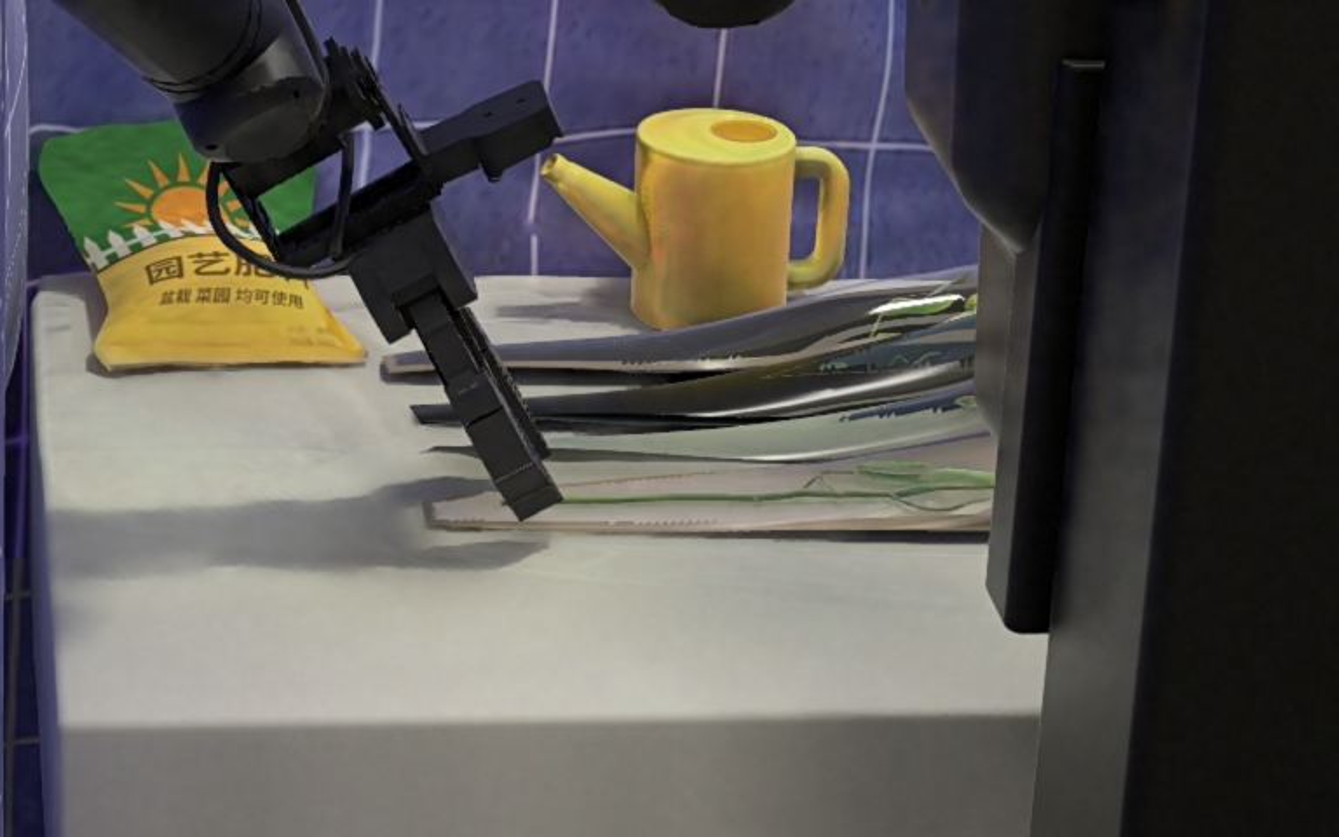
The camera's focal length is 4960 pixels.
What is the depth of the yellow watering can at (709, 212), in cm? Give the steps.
Real span ≈ 15.0 cm
Edges: (614, 251), (840, 160)
Apparent span = sqrt((840 - 614)^2 + (251 - 160)^2) = 244 px
Depth = focal length * real span / apparent span = 4960 * 15.0 / 244 = 304.9 cm
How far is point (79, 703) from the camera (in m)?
2.517
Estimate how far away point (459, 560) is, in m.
2.702
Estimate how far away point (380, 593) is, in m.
2.657
